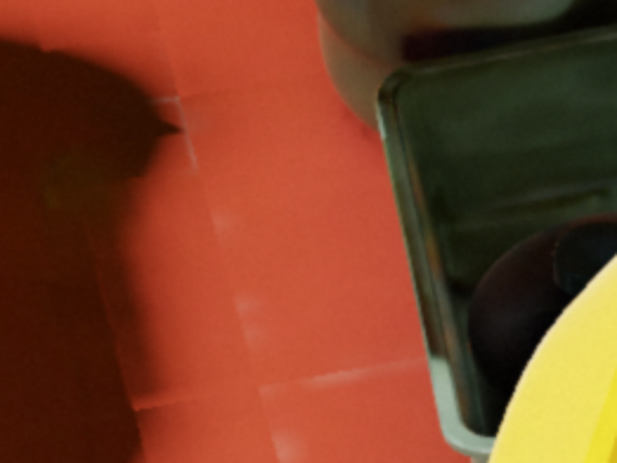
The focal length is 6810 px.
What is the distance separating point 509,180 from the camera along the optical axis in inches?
164.21

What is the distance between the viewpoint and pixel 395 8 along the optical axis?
4.151 metres

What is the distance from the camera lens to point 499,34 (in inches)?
162.81

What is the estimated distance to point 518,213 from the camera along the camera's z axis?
4.175 metres

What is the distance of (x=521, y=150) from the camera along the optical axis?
13.649ft

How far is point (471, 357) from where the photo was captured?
395.4 cm

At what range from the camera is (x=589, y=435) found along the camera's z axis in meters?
3.381

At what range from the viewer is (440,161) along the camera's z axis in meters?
4.154
